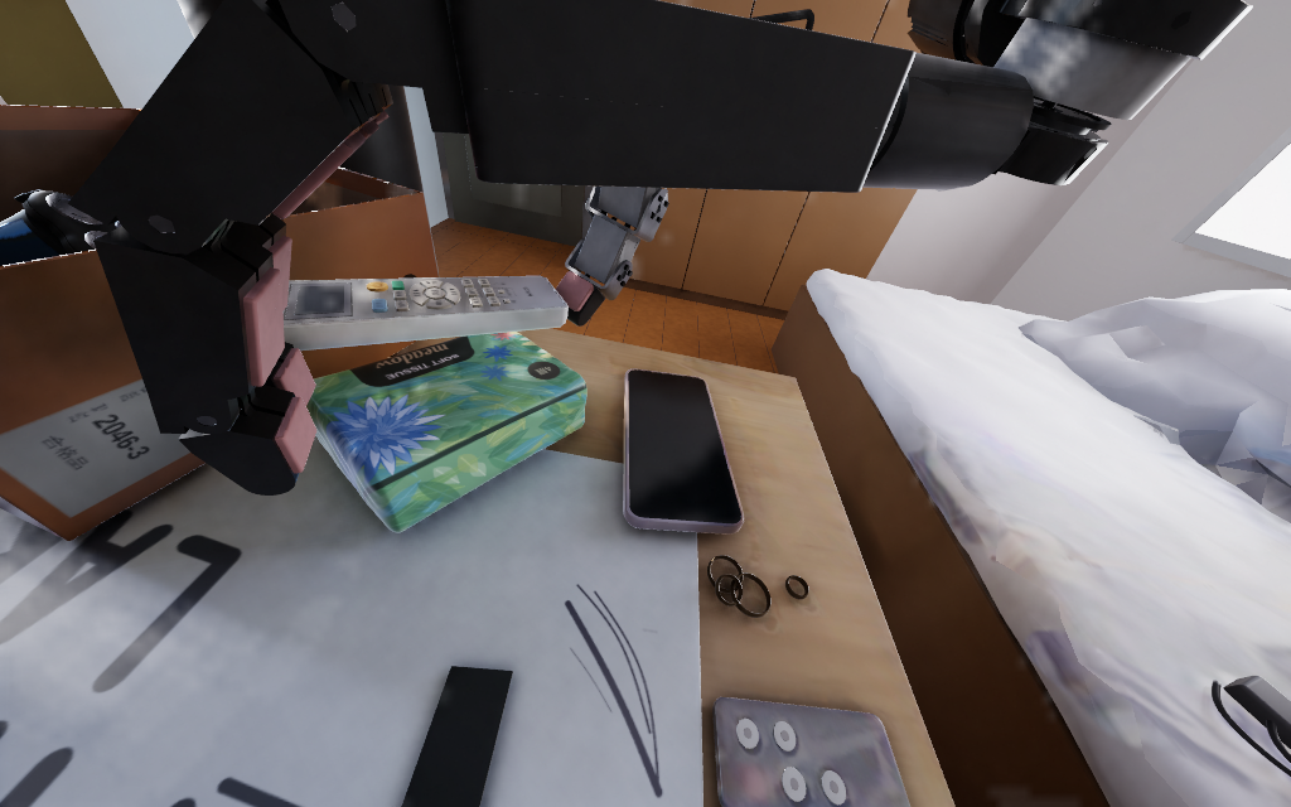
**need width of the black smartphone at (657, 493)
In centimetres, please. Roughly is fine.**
8 centimeters

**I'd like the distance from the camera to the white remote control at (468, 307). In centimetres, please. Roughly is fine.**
20 centimeters

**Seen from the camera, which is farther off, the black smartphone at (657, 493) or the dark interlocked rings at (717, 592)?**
the black smartphone

